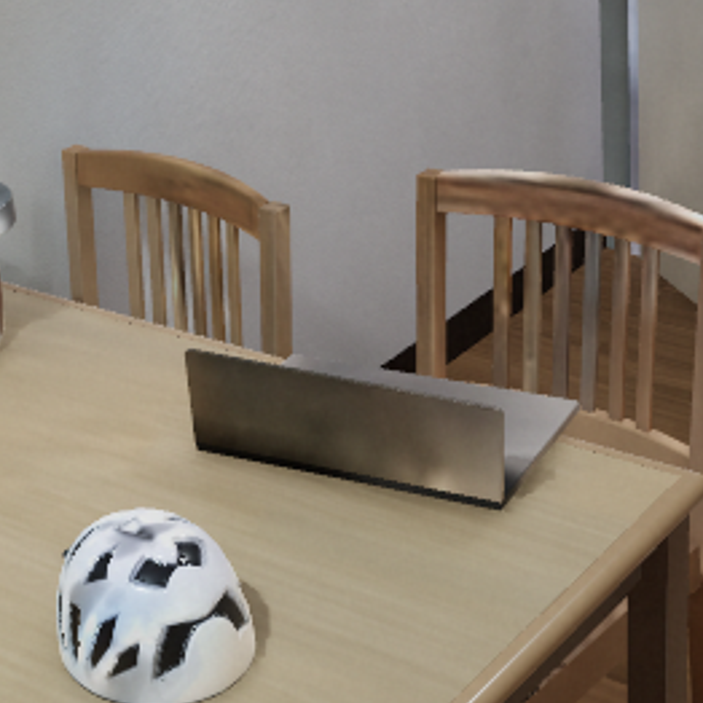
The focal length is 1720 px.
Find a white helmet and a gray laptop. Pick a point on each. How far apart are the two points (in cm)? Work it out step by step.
White helmet: at (156, 623), depth ≈ 154.9 cm
Gray laptop: at (465, 444), depth ≈ 179.2 cm
Gap in the image plane ≈ 33.8 cm
Depth gap = 179.2 - 154.9 = 24.3 cm
Total distance = √(gap in the image plane² + depth gap²) = √(33.8² + 24.3²) = 41.6 cm
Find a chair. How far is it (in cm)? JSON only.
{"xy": [487, 197], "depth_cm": 237.9}
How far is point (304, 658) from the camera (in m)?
1.62
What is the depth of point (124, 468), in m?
1.97
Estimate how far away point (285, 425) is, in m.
1.90
